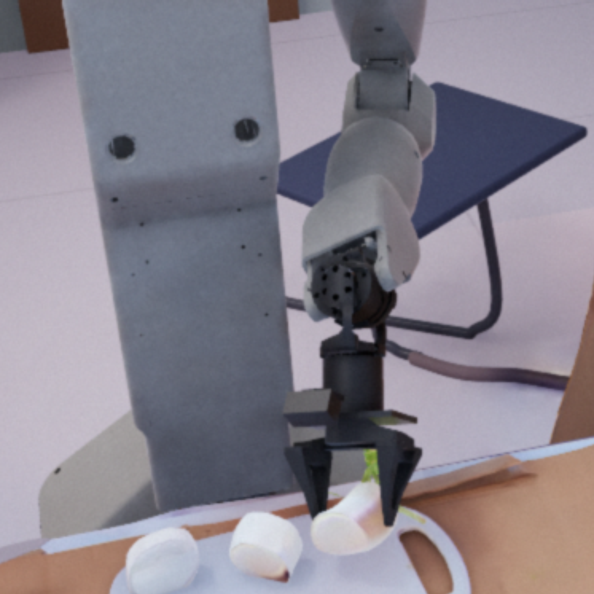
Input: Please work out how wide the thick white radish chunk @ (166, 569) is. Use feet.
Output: 0.2
